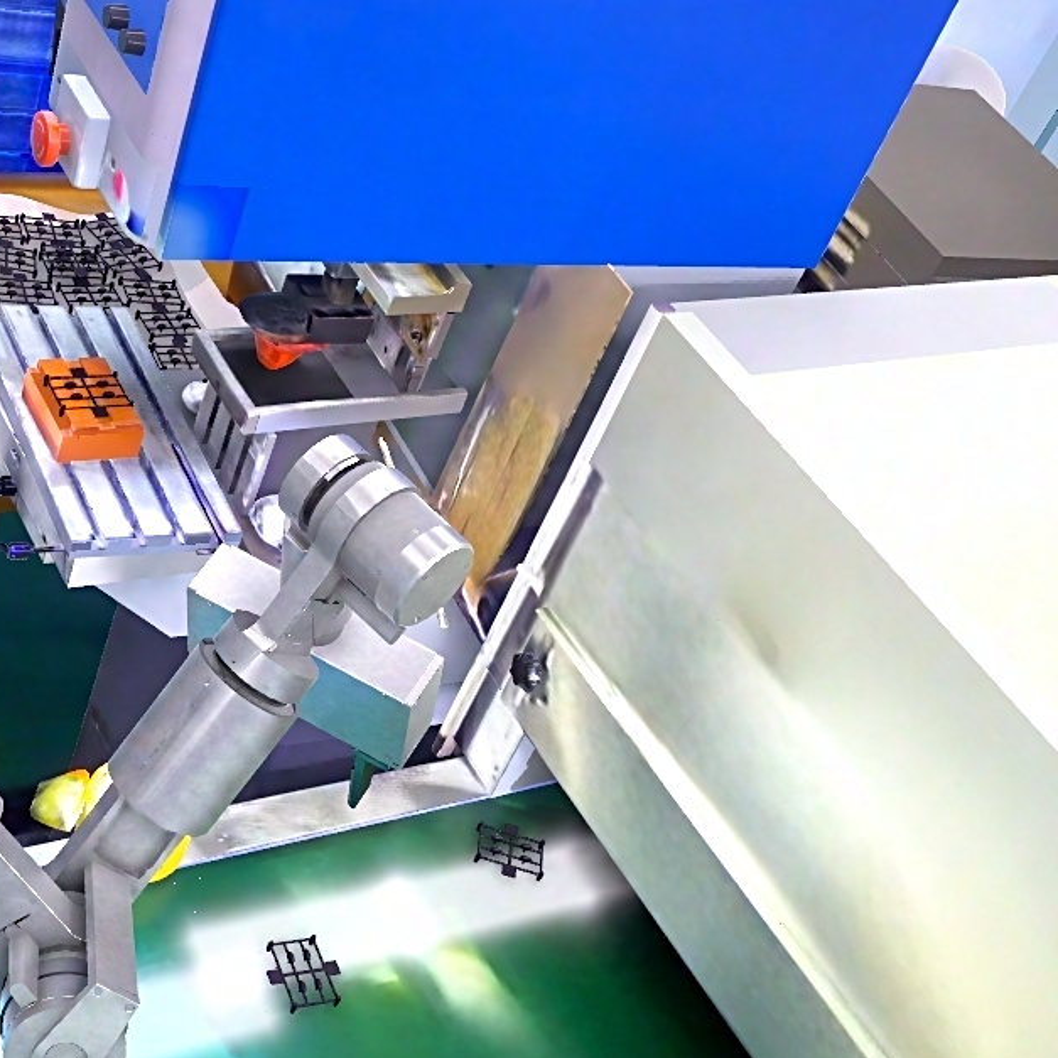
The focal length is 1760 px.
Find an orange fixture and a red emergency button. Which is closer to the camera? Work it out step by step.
Orange fixture: at (125, 426), depth ~ 143.4 cm
Red emergency button: at (49, 135), depth ~ 124.2 cm
Compare the depths: 124.2 < 143.4
Answer: red emergency button
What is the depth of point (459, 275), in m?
1.39
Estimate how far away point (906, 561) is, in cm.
121.7
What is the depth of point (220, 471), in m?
1.59
